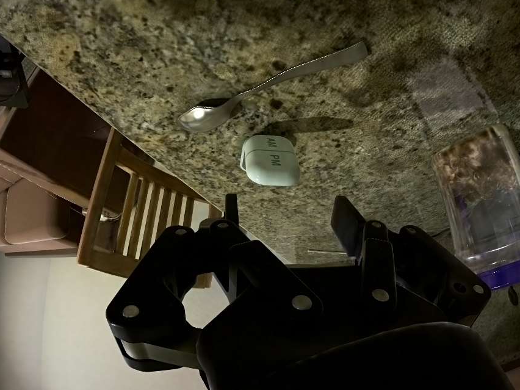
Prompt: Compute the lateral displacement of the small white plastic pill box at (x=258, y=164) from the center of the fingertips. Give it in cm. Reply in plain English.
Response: The sideways correction needed to align the end effector with the small white plastic pill box at (x=258, y=164) is 1.4 cm to the left.

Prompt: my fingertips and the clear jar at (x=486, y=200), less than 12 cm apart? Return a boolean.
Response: false

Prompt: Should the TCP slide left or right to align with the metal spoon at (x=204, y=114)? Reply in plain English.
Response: With respect to the fingers, the metal spoon at (x=204, y=114) is located on the left.

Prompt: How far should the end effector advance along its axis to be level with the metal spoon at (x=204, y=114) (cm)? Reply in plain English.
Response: For the fingertips to be even with the metal spoon at (x=204, y=114), the arm must advance 6.8 cm.

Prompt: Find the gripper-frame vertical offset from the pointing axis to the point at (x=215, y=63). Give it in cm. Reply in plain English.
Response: In the gripper frame, the vertical correction needed to align with the point at (x=215, y=63) is 9.0 cm up.

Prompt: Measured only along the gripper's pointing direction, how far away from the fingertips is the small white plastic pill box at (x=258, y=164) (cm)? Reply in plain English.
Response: Projected onto the approach axis, the distance from the fingertips to the small white plastic pill box at (x=258, y=164) comes to 4.4 cm.

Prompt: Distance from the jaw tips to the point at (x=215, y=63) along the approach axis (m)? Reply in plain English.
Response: Ignoring sideways offset, the point at (x=215, y=63) is ahead of the fingertips along the gripper's pointing direction by 0.050 m.

